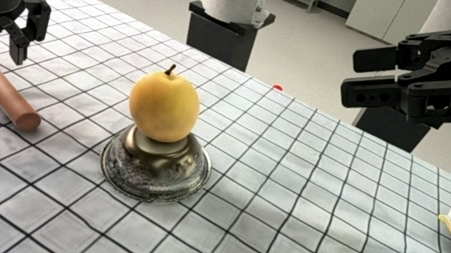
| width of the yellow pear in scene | 3 in. |
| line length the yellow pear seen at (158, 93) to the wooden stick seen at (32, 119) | 7 in. |
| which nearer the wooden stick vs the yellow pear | The yellow pear. |
